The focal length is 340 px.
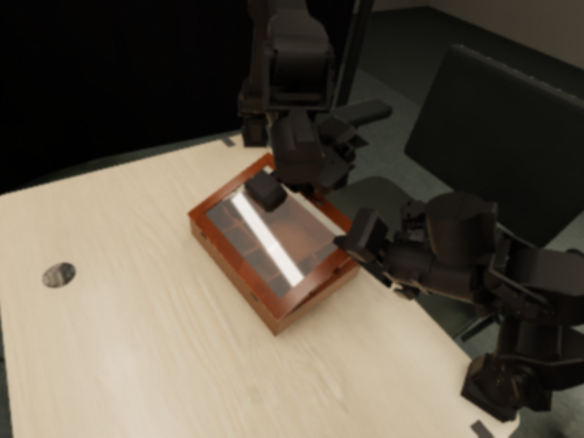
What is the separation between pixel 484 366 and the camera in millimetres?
479

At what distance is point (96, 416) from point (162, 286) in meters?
0.20

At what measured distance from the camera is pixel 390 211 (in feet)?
3.27

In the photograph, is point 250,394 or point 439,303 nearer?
point 250,394

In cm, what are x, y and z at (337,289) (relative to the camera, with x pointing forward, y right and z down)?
(60.4, 7.8, 12.3)

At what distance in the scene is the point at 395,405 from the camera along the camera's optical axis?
49.3 centimetres

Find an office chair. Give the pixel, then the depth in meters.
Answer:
[564,148], 0.717 meters

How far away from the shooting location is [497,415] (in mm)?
492

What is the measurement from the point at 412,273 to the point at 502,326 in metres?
0.14

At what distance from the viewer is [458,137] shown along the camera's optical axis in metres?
0.89

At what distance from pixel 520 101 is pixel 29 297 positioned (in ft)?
3.28

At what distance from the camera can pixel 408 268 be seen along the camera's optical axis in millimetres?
443

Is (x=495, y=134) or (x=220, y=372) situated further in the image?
(x=495, y=134)

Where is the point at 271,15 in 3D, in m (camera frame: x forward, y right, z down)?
(0.427, -0.026, -0.253)

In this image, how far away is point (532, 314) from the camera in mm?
349

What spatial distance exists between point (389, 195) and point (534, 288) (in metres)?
0.71

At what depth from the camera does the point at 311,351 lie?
1.740ft

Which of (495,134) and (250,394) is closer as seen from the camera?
(250,394)
